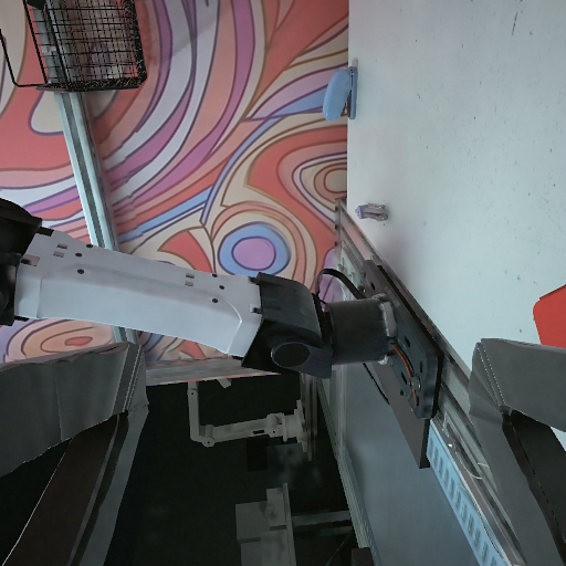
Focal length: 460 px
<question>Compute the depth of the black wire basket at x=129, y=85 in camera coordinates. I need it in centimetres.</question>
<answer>About 50.6 centimetres</answer>
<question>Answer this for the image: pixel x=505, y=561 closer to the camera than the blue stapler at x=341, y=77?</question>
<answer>Yes</answer>
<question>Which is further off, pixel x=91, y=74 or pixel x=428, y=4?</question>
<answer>Pixel x=91, y=74</answer>
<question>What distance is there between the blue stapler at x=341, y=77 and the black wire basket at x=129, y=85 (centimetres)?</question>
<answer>About 24.2 centimetres</answer>
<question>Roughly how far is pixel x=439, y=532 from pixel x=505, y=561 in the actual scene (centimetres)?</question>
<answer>About 14.0 centimetres</answer>
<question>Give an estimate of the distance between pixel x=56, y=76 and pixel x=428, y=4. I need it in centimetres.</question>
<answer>About 47.1 centimetres</answer>
